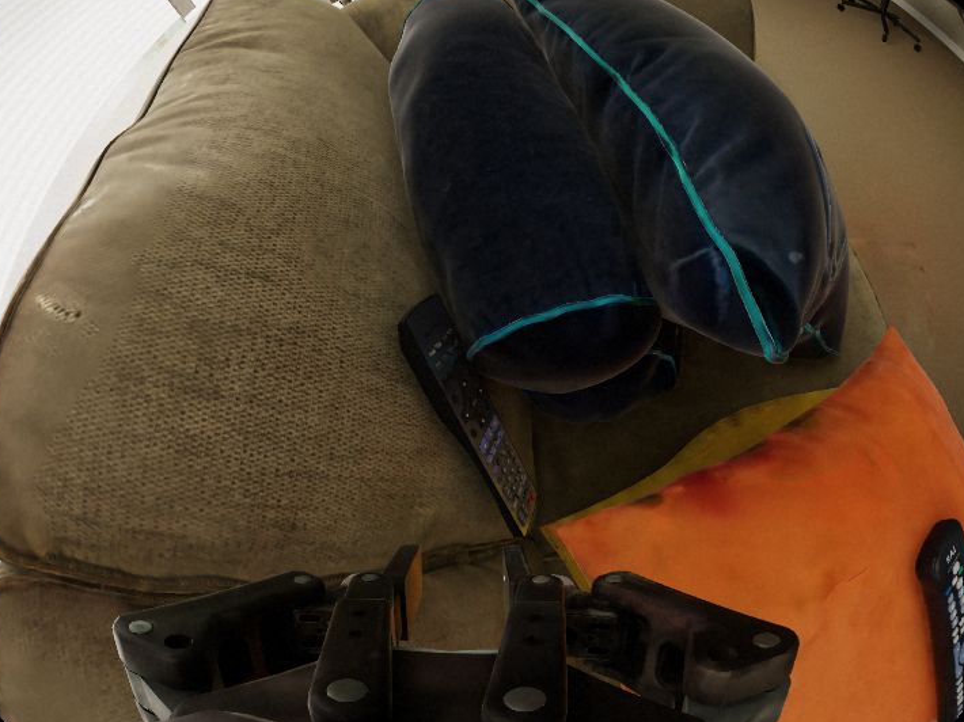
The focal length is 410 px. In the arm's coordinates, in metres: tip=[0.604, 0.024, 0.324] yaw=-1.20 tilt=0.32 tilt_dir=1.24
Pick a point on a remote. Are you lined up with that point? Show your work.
Remote: pixel (439, 354)
Going straight down, the gripper lands at: (544, 522)
Offset right in the picture ≈ -0.040 m
Offset up in the picture ≈ 0.115 m
Picture right, in the arm's axes = (cos(yaw), sin(yaw)) = (cos(-1.20), sin(-1.20)) = (0.362, -0.932)
Picture up, in the arm's axes = (-sin(yaw), cos(yaw)) = (0.932, 0.362)
Move = offset right × picture right + offset up × picture up = -0.040 × (0.362, -0.932) + 0.115 × (0.932, 0.362) = (0.093, 0.079) m
Target = tip + move = (0.604, 0.024) + (0.093, 0.079) = (0.697, 0.103) m
Distance to move = √(0.093² + 0.079²) = 0.122 m
Lined up (within 0.02 m)? 0.122 ≥ 0.02, so no
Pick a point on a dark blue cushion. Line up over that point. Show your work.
Dark blue cushion: pixel (455, 90)
Going straight down, the gripper lands at: (544, 522)
Offset right in the picture ≈ -0.011 m
Offset up in the picture ≈ 0.282 m
Picture right, in the arm's axes = (cos(yaw), sin(yaw)) = (cos(-1.20), sin(-1.20)) = (0.362, -0.932)
Picture up, in the arm's axes = (-sin(yaw), cos(yaw)) = (0.932, 0.362)
Move = offset right × picture right + offset up × picture up = -0.011 × (0.362, -0.932) + 0.282 × (0.932, 0.362) = (0.259, 0.112) m
Target = tip + move = (0.604, 0.024) + (0.259, 0.112) = (0.863, 0.136) m
Distance to move = √(0.259² + 0.112²) = 0.282 m
Lined up to begin with (within 0.02 m)? 0.282 ≥ 0.02, so no
